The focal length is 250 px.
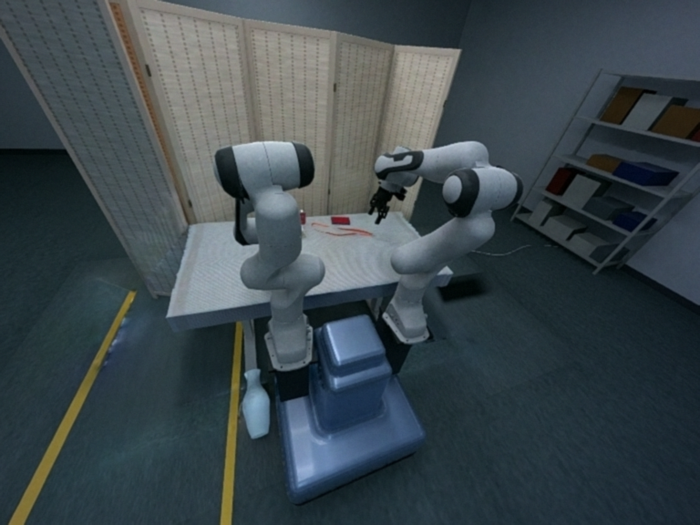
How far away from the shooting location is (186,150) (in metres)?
1.336

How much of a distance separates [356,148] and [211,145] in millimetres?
943

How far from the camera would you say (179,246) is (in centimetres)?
161.0

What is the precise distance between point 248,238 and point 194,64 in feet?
3.295

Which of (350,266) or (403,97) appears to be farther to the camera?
(403,97)

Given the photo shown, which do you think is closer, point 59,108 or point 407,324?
point 407,324

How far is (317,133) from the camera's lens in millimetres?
1575

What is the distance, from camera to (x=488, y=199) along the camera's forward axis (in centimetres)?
61.6

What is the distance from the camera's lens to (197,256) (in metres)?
1.304

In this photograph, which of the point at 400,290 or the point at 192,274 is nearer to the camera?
the point at 400,290

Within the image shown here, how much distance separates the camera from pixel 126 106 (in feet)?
3.625

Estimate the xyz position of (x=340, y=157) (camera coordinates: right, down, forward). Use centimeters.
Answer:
(-6.7, -73.3, 173.7)

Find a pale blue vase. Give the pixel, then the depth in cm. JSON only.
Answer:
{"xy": [252, 404], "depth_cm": 132.1}

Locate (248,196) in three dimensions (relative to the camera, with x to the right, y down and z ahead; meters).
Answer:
(-0.220, -0.143, 0.540)

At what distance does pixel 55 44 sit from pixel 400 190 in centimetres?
149.4

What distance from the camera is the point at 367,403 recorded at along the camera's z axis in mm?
1096

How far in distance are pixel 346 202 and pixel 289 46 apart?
3.359ft

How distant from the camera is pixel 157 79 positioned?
111.9 cm
